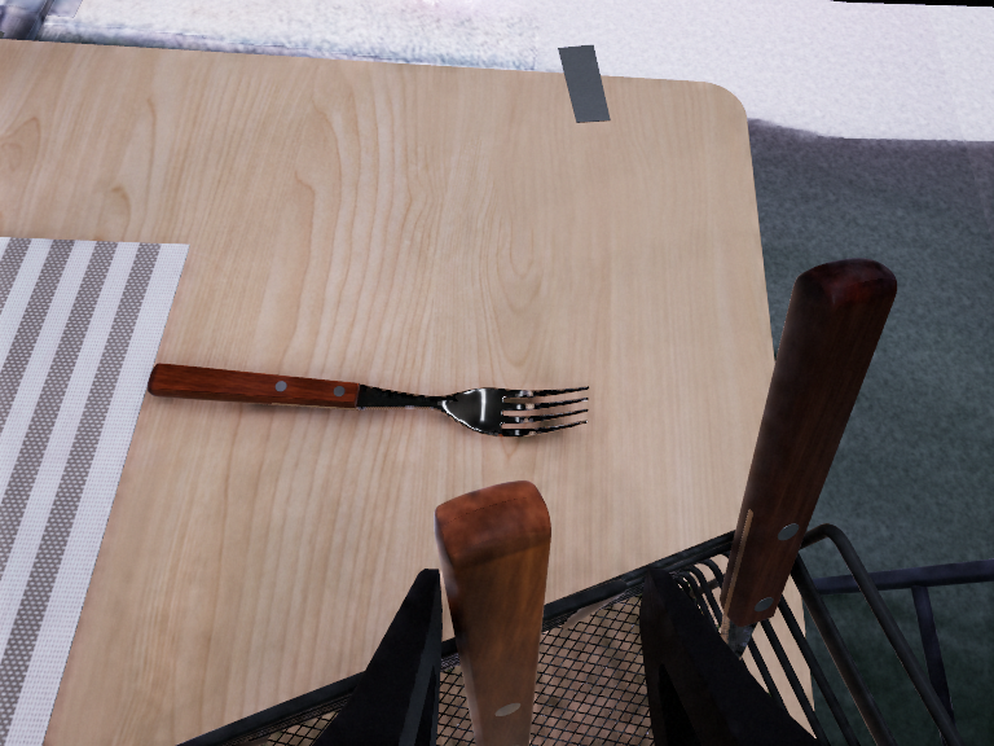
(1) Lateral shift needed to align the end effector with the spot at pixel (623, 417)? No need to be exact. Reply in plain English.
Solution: I'd say 0.05 m right.
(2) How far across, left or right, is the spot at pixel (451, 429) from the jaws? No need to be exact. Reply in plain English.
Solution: About 0.03 m left.
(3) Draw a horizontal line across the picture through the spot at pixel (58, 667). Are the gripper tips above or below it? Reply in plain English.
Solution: The gripper tips appear above the spot at pixel (58, 667) in the picture.
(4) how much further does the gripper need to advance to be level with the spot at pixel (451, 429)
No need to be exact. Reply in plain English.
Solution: About 0.17 m, forward only.
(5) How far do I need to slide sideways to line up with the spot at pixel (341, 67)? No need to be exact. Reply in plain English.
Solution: About 0.10 m left.
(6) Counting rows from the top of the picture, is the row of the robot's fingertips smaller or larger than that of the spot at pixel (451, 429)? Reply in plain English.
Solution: The row number is larger for the robot's fingertips.
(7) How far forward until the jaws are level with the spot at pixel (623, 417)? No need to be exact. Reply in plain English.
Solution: About 0.17 m.
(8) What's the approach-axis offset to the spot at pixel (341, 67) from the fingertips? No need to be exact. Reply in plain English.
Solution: Approximately 0.36 m.
